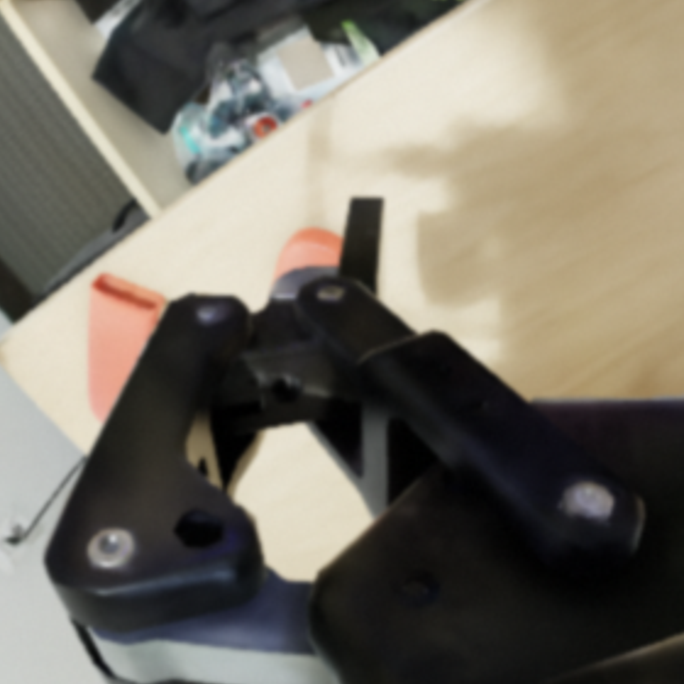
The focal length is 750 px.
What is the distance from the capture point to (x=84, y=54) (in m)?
0.525

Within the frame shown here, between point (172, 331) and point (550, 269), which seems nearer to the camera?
point (172, 331)

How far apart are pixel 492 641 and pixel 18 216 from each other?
1.484m

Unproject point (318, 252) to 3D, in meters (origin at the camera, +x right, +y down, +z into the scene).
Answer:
(-0.011, -0.043, 0.364)

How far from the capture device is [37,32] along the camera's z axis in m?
0.487

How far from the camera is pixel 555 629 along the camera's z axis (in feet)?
0.226

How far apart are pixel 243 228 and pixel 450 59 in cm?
14.1

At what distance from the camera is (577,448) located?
80mm

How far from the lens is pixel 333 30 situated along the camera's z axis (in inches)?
19.41

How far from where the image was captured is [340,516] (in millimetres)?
506

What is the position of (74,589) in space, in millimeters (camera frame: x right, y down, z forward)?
(-28, 26, 73)

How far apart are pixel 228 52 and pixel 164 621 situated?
1.646 feet

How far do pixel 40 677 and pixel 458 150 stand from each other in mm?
1183

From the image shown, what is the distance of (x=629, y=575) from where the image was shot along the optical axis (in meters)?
0.073

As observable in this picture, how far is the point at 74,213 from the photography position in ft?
4.400

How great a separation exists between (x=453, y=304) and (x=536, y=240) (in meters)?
0.057

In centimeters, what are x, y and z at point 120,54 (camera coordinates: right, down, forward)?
(-16.9, -21.0, 51.7)

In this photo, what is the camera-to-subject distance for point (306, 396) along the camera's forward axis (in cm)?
12.1
